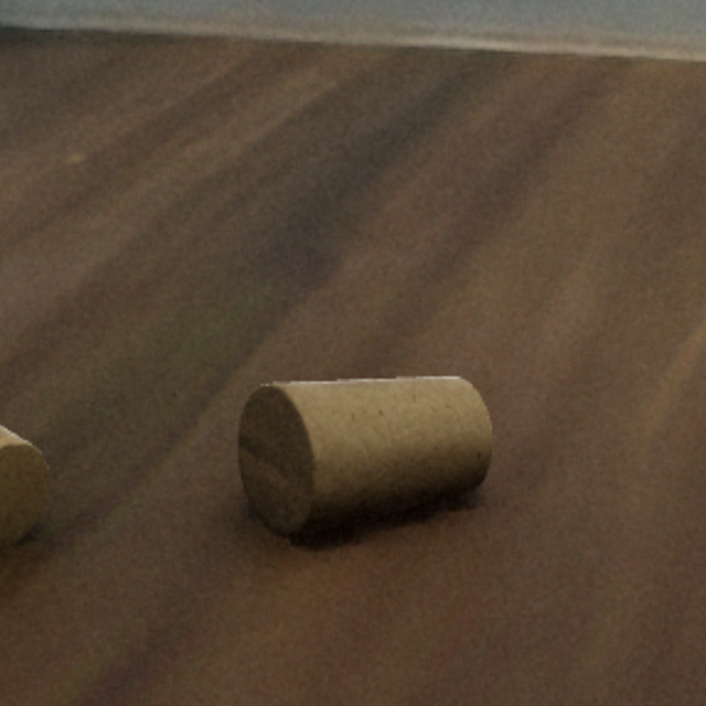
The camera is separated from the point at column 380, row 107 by 622 mm.
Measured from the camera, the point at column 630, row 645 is 356 mm away.
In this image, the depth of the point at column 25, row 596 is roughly 375 mm.
